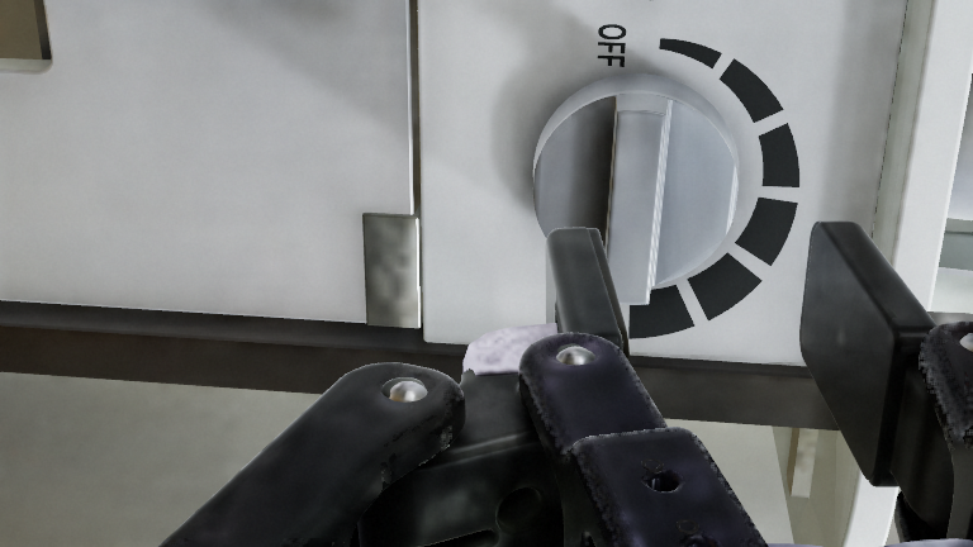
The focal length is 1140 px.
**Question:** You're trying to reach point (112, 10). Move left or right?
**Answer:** Left.

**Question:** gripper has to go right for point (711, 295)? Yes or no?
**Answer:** Yes.

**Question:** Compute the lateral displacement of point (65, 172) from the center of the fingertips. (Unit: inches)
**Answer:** 4.8 inches to the left.

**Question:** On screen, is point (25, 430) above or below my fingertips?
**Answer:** Below.

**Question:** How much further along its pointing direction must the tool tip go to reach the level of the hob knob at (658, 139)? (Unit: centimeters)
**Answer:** 3.7 centimeters.

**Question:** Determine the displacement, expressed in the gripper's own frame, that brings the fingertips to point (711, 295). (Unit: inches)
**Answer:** 0.6 inches to the right, 1.2 inches down and 2.3 inches forward.

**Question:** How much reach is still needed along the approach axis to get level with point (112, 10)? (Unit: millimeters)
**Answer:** 77 millimeters.

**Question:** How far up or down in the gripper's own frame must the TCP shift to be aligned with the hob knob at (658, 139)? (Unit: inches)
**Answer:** 0.4 inches up.

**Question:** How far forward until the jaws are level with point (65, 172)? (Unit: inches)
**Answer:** 3.1 inches.

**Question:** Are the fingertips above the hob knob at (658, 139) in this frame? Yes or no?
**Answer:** No.

